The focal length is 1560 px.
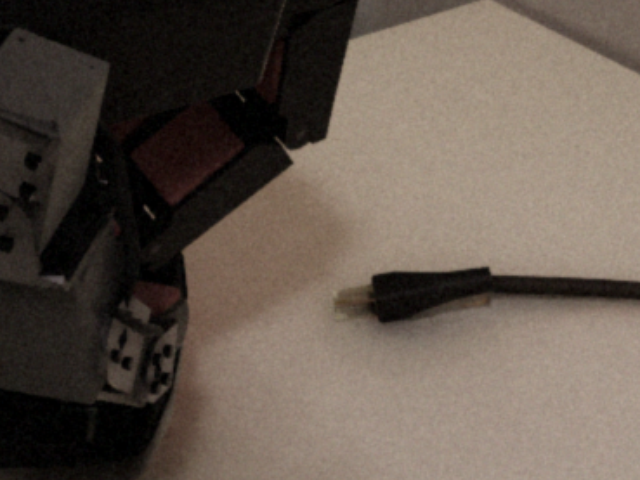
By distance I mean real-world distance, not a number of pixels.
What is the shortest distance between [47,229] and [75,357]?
38 mm

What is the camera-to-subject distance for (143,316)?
0.409 m

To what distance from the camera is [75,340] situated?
1.254ft

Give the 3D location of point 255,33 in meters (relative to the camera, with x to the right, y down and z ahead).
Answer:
(-0.017, -0.056, 0.427)

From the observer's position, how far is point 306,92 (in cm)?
47.5

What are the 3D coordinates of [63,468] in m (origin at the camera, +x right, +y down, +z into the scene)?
(-0.077, 0.069, 0.477)

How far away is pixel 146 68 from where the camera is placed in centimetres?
40.9

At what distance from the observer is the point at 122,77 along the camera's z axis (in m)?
0.405

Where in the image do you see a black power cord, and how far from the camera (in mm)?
[398, 304], 608 mm

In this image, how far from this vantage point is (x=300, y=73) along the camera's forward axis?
46.6 cm

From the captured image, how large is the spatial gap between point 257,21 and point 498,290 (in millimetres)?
236

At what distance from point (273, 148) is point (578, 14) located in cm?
40.1

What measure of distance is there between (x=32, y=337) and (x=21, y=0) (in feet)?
0.267

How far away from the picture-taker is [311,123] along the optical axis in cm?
48.8

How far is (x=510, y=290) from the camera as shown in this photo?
62.8 centimetres
